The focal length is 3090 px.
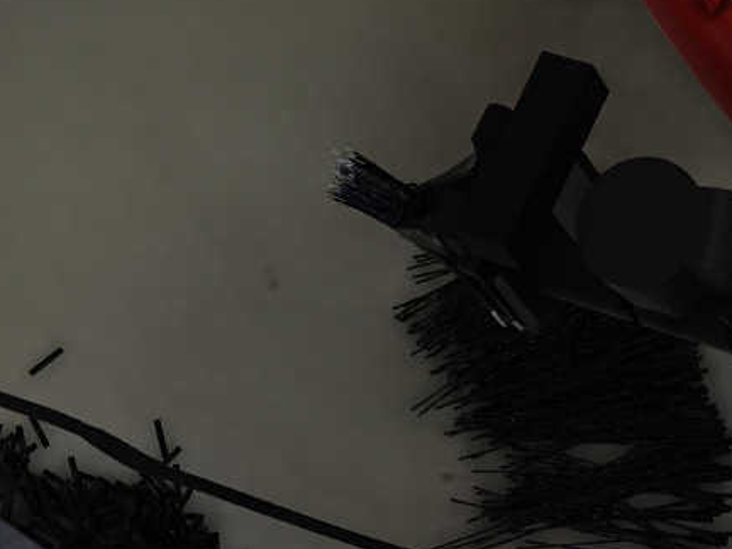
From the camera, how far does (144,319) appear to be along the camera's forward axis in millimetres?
1562

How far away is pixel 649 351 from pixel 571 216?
271 millimetres

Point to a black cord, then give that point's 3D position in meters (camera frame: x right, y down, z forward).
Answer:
(26, 407), at (-0.141, 0.055, 1.285)

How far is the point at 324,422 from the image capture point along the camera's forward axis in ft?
5.15

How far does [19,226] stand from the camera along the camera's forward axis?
1558mm

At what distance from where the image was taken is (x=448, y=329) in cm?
158.3

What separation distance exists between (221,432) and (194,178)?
0.430ft

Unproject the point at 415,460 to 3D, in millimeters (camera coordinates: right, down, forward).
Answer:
(25, 95, 1576)

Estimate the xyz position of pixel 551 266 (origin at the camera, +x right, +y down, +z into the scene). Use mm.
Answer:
(83, -3, 1379)

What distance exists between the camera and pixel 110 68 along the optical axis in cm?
158.0

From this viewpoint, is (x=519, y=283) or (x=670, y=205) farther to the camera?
(x=519, y=283)

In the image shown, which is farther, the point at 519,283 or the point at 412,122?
the point at 412,122

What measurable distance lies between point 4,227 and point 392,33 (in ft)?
0.75

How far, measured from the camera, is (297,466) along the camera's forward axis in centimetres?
156.4

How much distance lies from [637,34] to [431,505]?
0.904 ft

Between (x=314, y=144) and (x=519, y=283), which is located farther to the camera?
(x=314, y=144)

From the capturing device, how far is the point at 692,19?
1.56 m

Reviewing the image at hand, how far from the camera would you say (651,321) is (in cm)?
136.4
